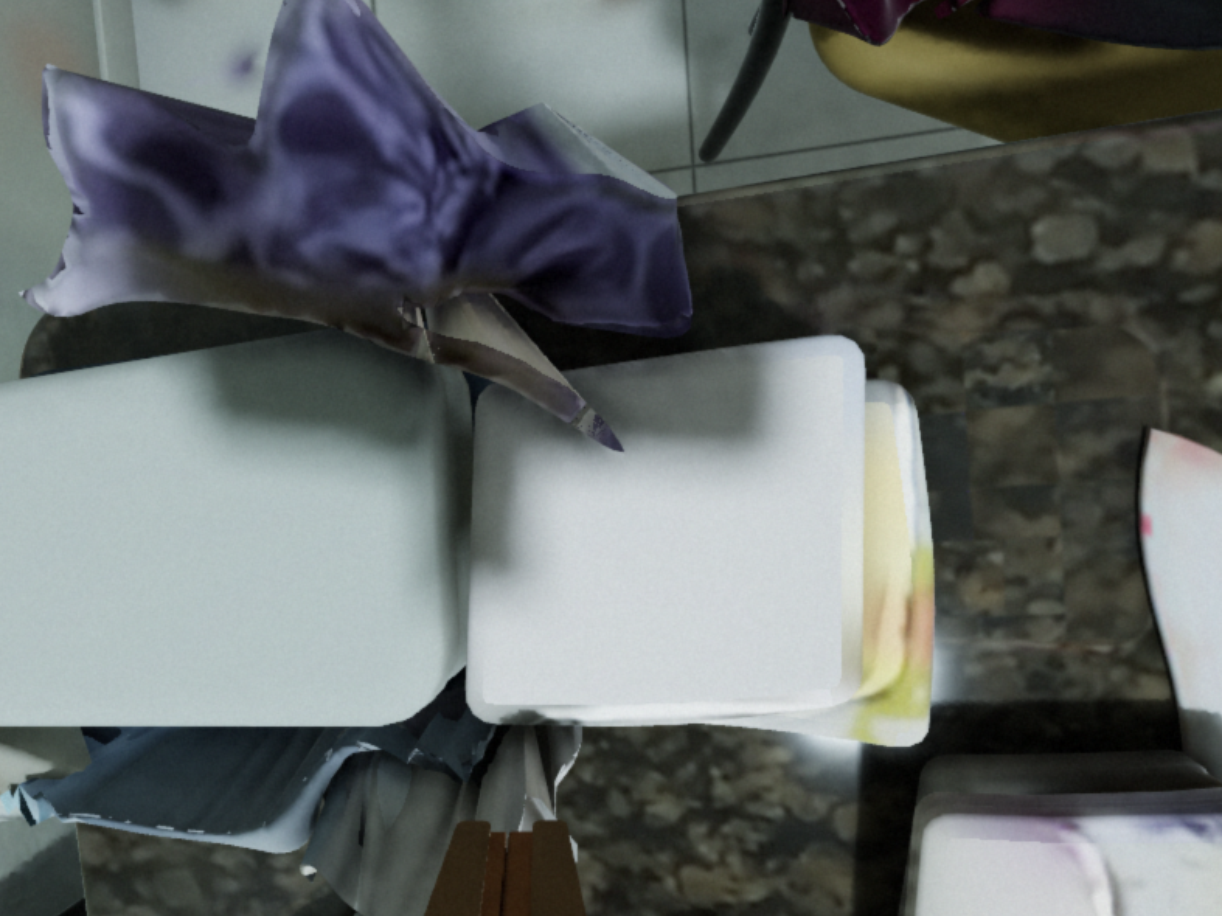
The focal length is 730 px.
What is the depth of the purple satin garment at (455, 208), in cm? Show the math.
True size: about 15.3 cm
Endpoints: (42, 109), (686, 264)
Size in the image = sqrt((686 - 42)^2 + (264 - 109)^2) = 662 px
Distance from the camera = focal length * true size / size in the image = 730 * 15.3 / 662 = 16.9 cm
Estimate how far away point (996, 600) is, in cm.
24.9
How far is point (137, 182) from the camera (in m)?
0.17
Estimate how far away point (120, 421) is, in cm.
20.4
